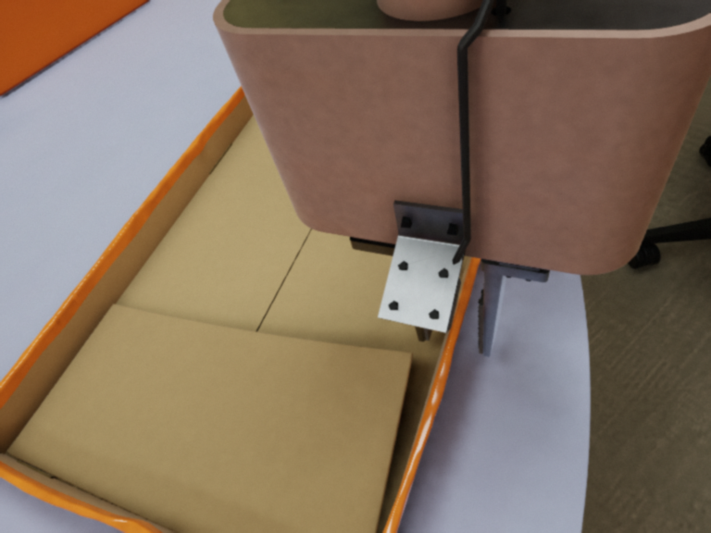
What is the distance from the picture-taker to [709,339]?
1033mm

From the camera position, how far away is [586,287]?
1.157 metres

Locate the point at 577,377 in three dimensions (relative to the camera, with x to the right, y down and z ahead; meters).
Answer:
(0.127, 0.063, 0.292)

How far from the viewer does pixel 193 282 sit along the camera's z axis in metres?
0.384

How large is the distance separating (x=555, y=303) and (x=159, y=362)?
0.259 metres

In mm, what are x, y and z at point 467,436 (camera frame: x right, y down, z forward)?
(62, 94, 282)

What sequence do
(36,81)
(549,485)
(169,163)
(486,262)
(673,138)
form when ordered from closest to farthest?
1. (673,138)
2. (486,262)
3. (549,485)
4. (169,163)
5. (36,81)

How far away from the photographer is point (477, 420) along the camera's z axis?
287 mm

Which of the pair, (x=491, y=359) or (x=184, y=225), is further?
(x=184, y=225)

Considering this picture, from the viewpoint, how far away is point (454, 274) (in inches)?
7.57

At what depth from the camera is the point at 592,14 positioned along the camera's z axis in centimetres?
12.8

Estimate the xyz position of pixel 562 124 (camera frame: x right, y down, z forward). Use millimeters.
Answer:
(58, -40, 143)

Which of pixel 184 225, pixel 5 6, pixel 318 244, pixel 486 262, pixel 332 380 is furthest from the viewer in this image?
pixel 5 6

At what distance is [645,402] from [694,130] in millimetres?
853

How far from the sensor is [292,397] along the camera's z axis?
0.974ft

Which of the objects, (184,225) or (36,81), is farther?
(36,81)

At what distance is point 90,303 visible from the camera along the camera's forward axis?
0.368m

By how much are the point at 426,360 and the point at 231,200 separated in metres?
0.225

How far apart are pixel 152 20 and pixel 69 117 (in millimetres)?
218

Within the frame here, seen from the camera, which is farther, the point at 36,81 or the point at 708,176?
the point at 708,176

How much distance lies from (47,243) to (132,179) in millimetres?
93

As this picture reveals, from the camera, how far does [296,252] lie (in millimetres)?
384

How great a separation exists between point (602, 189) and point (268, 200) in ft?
1.018
